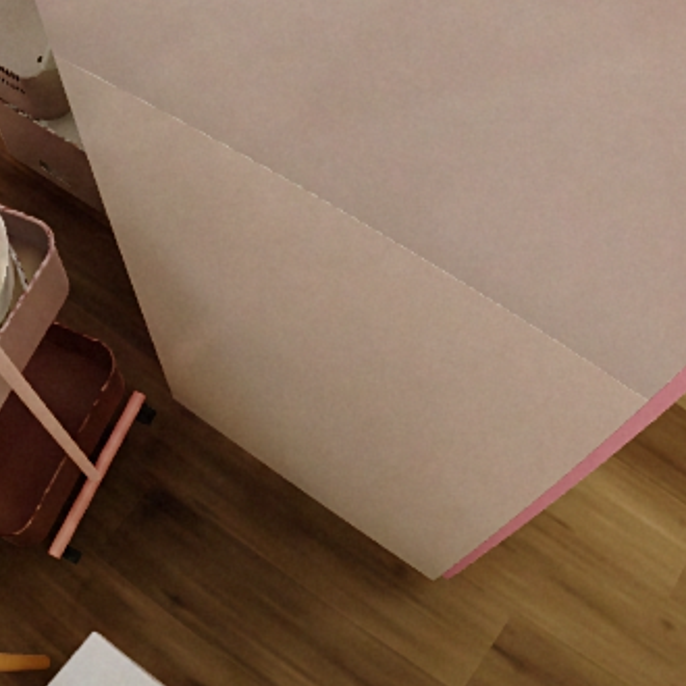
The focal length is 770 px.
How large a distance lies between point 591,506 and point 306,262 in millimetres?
809

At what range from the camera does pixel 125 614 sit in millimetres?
1069

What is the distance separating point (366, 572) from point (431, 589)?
0.101 metres

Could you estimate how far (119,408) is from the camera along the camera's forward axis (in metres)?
1.208

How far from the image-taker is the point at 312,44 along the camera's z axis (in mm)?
384

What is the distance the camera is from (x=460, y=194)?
0.414 m

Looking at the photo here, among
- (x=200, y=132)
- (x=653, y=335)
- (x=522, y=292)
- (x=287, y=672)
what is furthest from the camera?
(x=287, y=672)

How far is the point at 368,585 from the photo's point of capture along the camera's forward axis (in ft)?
3.663

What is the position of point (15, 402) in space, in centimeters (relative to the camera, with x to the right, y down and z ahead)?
(-49.7, 9.3, 110.4)

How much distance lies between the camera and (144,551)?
111.2cm

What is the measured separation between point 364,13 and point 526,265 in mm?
166

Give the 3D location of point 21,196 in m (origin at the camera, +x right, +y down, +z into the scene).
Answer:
(-0.612, -0.283, 1.375)

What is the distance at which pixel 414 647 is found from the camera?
108.0 centimetres

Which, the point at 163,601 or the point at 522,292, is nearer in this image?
the point at 522,292

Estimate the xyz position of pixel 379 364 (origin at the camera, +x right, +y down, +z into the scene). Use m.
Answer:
(0.031, 0.018, 0.649)

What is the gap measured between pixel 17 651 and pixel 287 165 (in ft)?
2.977

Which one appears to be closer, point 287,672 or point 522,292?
point 522,292

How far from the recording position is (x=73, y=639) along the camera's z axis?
1045 mm

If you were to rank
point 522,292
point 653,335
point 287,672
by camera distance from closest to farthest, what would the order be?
point 653,335, point 522,292, point 287,672

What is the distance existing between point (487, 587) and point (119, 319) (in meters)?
0.744

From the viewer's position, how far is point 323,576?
43.99 inches

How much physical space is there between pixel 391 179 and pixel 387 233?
5.3 centimetres

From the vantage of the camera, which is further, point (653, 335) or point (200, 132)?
point (200, 132)
